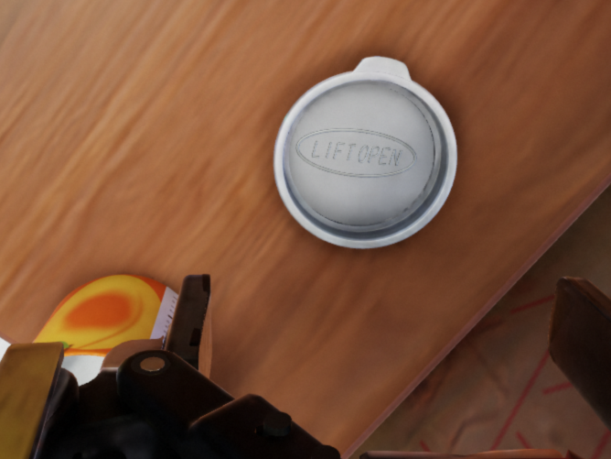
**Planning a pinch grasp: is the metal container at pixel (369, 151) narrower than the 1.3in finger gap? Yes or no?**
No.

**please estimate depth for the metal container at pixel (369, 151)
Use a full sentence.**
Along the camera's viewing axis, the metal container at pixel (369, 151) is 23.0cm out.

